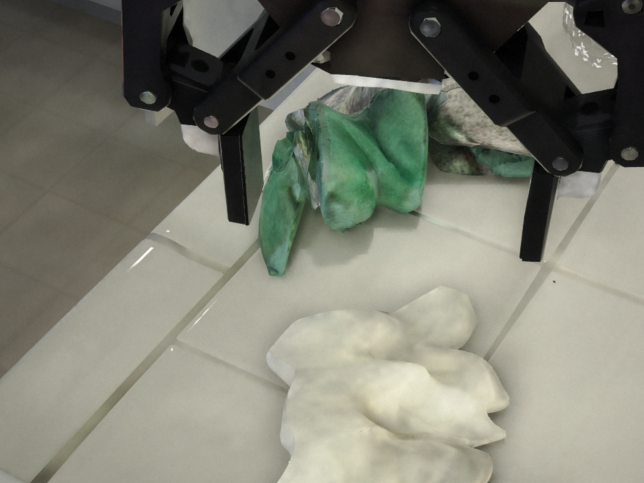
Input: In three-dimensional space, how far apart are the point at x=634, y=393 and the point at x=193, y=427? Reply in plain English.
Output: Measured in 3D, the distance from the point at x=634, y=393 to the point at x=193, y=427 is 6.5in.
Input: Going by depth from the camera, is the point at x=582, y=116 the nearer one relative to the point at x=95, y=75? Answer yes or no.
Output: Yes
Input: Is the distance from the camera to the point at x=285, y=472 greater than the distance to the point at x=549, y=76? Answer yes or no.
Output: Yes
Input: what is distance of the point at x=193, y=427 to the camera
Reply in plain English.
Output: The camera sees the point at x=193, y=427 at a depth of 18.8in.
Input: how far away is the point at x=285, y=472 from the point at x=95, y=75
Reply in plain English.
Output: The distance of the point at x=95, y=75 from the point at x=285, y=472 is about 70.8in.
Input: depth from camera for the point at x=513, y=372
Reply in plain English.
Output: Along the camera's viewing axis, the point at x=513, y=372 is 19.4in out.
Input: Estimate depth: the point at x=634, y=393. Reply in plain English.
Output: In camera coordinates, the point at x=634, y=393 has a depth of 19.0in.
